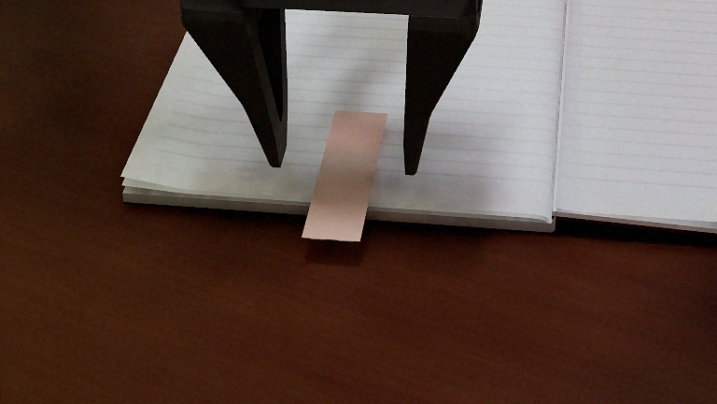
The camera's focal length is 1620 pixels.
Is the spot at column 77, row 19 located more distant from the camera compared to the spot at column 210, row 331? Answer: yes
Estimate the true distance between the spot at column 107, row 383 and the spot at column 651, row 94. Measure in inches. Answer: approx. 8.9 inches
Could you estimate how far the spot at column 612, row 245 is from the camera? Measure in inches. Answer: approx. 20.6 inches
what depth is the spot at column 107, row 383 at
Measure in inches. Answer: approx. 18.5 inches
